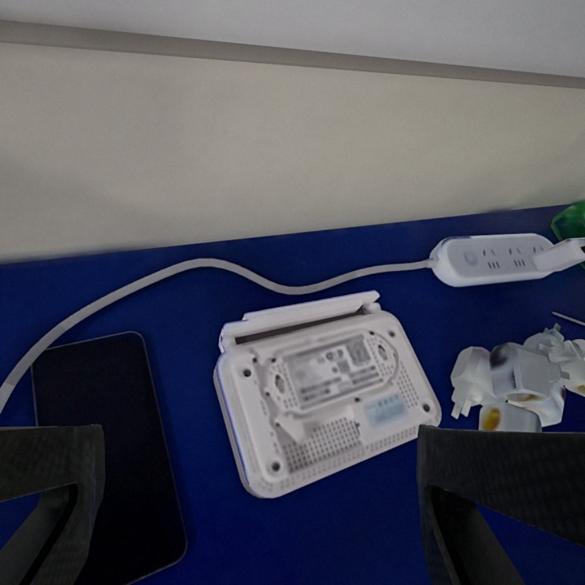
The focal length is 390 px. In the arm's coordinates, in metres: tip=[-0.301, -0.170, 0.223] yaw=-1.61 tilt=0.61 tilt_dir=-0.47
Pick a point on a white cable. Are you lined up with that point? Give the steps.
White cable: pixel (108, 299)
Where the gripper would land if it went straight down: (187, 493)
Gap right in the picture: about -0.084 m
Gap up in the picture: about 0.143 m
Picture right, in the arm's axes = (cos(yaw), sin(yaw)) = (cos(-1.61), sin(-1.61)) = (-0.039, -0.999)
Picture up, in the arm's axes = (-sin(yaw), cos(yaw)) = (0.999, -0.039)
Move = gap right * picture right + gap up * picture up = -0.084 * (-0.039, -0.999) + 0.143 * (0.999, -0.039) = (0.146, 0.078) m
New position = tip + move = (-0.301, -0.170) + (0.146, 0.078) = (-0.155, -0.092) m
Distance to move = sqrt(0.146^2 + 0.078^2) = 0.166 m
Lined up (within 0.02 m)? 0.166 >= 0.02, so no
